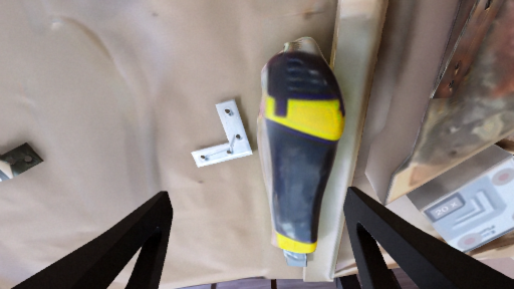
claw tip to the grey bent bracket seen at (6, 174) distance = 17.4 cm.
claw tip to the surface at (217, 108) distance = 6.7 cm.
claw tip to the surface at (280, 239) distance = 8.8 cm.
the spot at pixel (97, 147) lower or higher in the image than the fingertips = Higher.
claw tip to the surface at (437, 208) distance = 11.8 cm.
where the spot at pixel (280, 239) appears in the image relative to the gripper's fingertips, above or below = Below.
